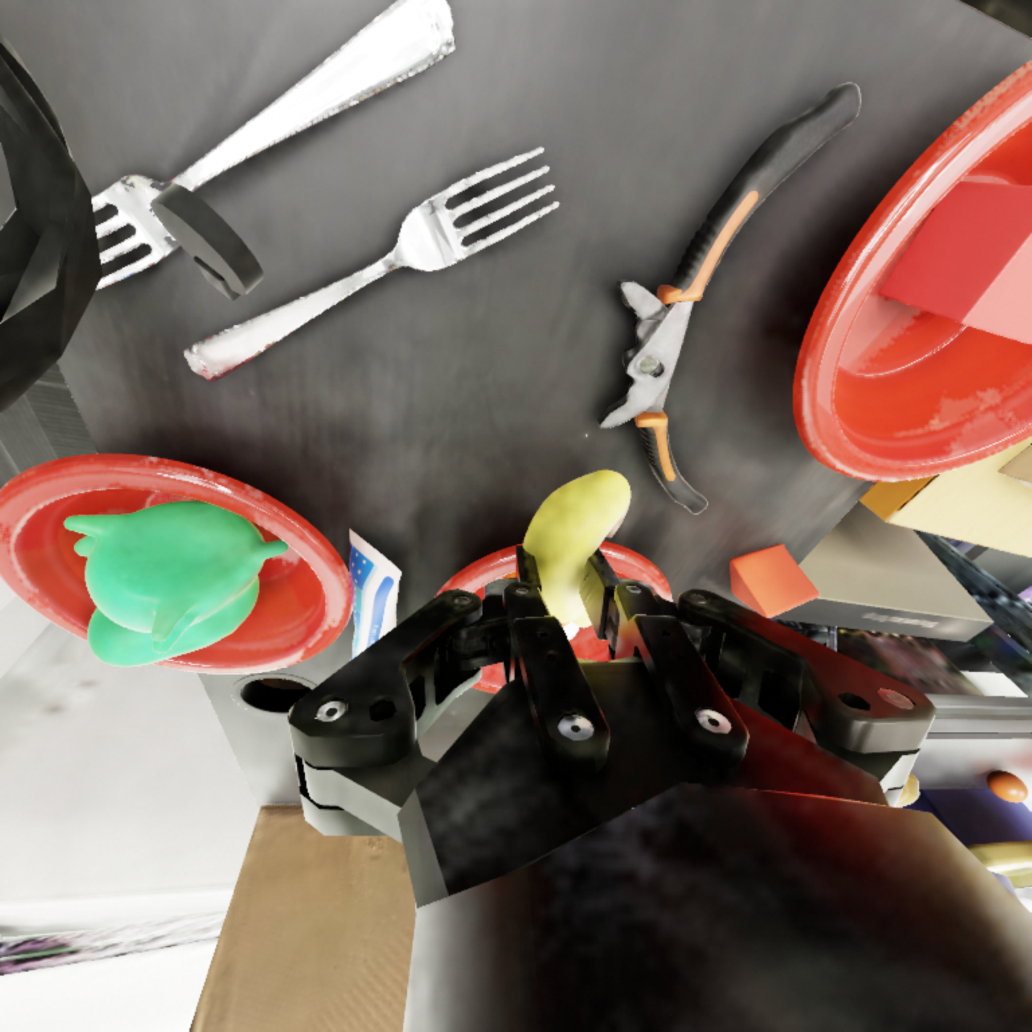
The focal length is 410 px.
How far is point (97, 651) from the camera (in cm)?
22.7
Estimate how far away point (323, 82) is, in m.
0.145
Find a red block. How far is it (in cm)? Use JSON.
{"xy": [767, 570], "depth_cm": 32.3}
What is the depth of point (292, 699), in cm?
43.6
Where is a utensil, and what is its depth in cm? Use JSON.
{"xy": [436, 231], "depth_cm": 17.7}
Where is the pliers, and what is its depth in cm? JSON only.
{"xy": [699, 266], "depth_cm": 18.3}
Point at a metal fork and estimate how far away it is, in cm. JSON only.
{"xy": [371, 70], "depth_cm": 14.5}
